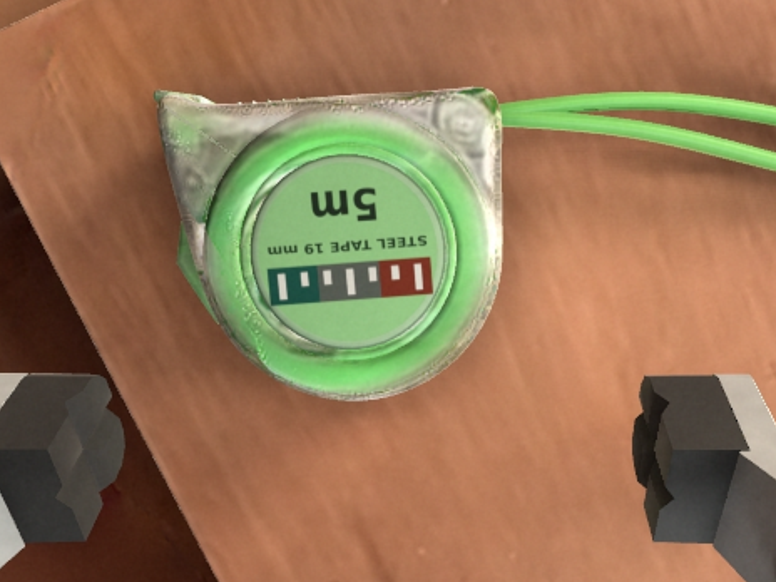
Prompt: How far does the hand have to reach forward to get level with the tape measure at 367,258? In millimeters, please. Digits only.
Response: 47

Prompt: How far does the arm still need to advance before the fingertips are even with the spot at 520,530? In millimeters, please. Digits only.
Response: 42

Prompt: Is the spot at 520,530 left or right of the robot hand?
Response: right

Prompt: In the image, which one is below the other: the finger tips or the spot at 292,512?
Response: the spot at 292,512

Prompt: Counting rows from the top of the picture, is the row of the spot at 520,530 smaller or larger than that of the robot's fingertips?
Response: larger

